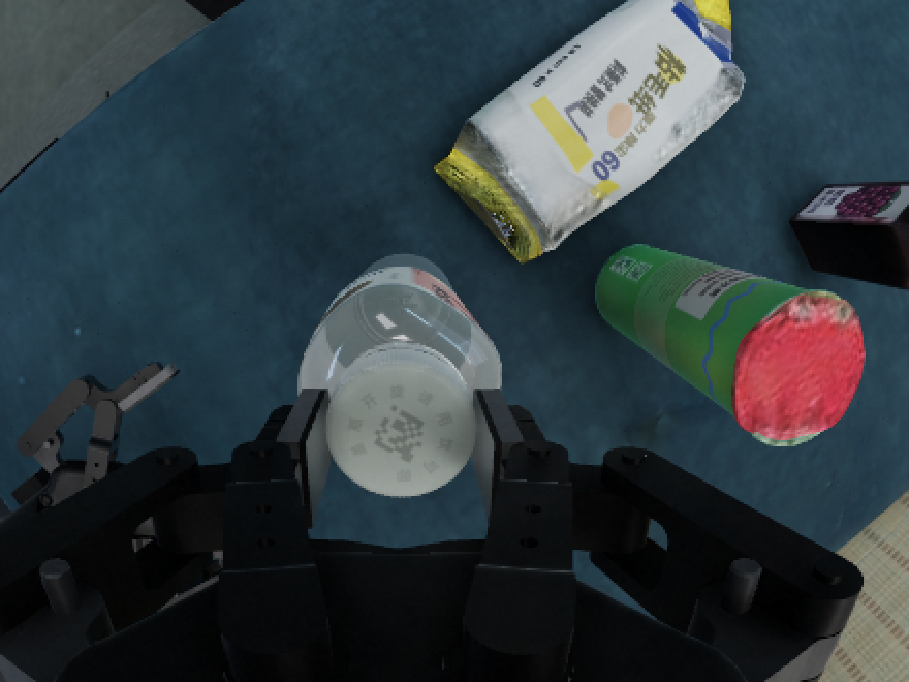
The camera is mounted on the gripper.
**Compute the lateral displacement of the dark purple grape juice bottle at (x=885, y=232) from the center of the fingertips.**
29.7 centimeters to the right

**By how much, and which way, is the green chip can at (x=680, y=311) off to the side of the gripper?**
13.6 centimeters to the right

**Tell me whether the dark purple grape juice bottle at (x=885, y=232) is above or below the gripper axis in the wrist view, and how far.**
4.4 centimeters up

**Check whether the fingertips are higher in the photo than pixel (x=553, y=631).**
yes

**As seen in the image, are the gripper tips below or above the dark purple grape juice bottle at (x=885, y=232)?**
below

